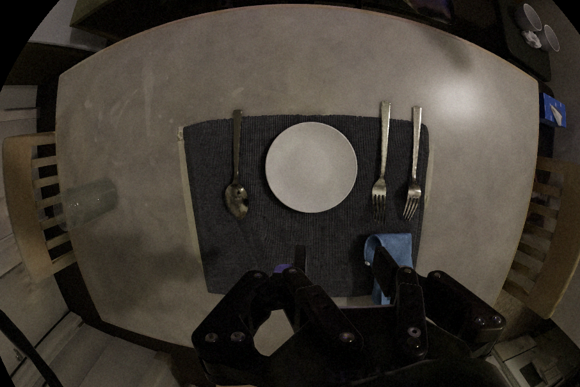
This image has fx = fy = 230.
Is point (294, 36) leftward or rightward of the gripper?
left
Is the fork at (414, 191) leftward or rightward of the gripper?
right
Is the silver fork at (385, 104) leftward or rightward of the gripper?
right
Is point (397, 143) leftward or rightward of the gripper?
right
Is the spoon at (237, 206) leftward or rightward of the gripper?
left
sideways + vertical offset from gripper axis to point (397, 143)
right: 4.9 inches, up: 3.7 inches
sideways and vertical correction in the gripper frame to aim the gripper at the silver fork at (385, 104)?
right: 4.0 inches, up: 6.1 inches
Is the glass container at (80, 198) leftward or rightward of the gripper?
left
